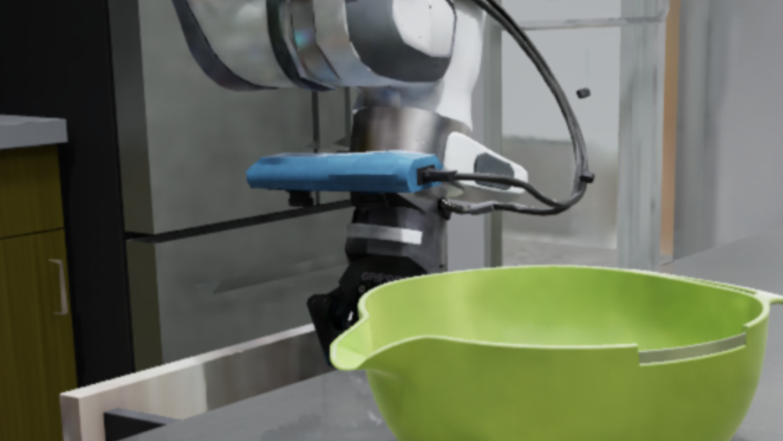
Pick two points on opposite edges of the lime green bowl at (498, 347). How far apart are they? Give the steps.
Actual span ≈ 16.9 cm
Opposite edges: (370, 389), (756, 389)
Span in pixels = 756 - 370 = 386 px
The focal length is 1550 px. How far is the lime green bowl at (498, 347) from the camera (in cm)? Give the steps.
Depth = focal length × actual span / span in pixels = 1550 × 16.9 / 386 = 67.9 cm
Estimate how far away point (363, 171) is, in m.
1.041
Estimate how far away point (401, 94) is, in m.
1.104
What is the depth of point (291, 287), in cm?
306.1
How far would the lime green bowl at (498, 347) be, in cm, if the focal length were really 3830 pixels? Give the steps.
Depth = focal length × actual span / span in pixels = 3830 × 16.9 / 386 = 167.7 cm
